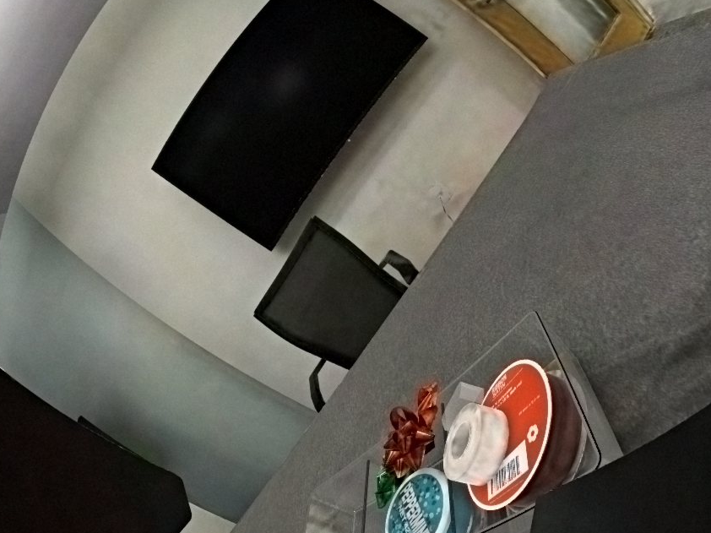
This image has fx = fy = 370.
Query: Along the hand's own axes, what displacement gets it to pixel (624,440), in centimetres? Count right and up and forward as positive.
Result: +14.3, -5.6, +12.2
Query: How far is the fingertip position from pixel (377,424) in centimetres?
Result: 43.8
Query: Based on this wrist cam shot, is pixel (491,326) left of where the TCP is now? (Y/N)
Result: N
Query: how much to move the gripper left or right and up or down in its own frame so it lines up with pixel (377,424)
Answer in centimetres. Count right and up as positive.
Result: -2.8, -16.3
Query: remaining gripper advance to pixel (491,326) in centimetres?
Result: 32.2
